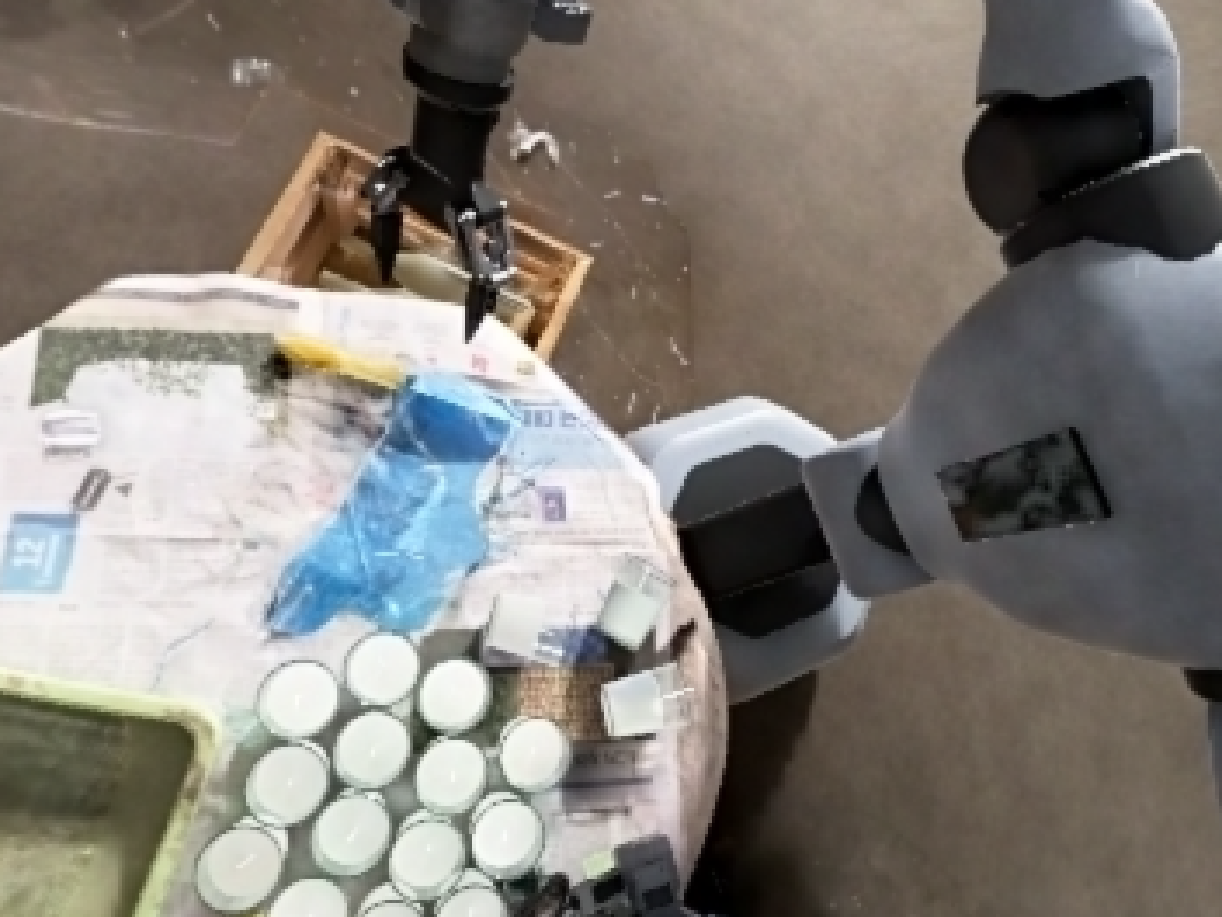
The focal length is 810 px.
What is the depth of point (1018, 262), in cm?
56.1
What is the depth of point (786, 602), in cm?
138.9
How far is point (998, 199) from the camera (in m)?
0.569
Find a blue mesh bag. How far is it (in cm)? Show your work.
Position in the image: (442, 474)
Endpoints: (349, 614), (494, 392)
Size in pixels = sqrt((494 - 349)^2 + (614 - 392)^2) = 265 px
Real size ≈ 27.6 cm
Depth = focal length * real size / size in pixels = 810 * 27.6 / 265 = 84.4 cm
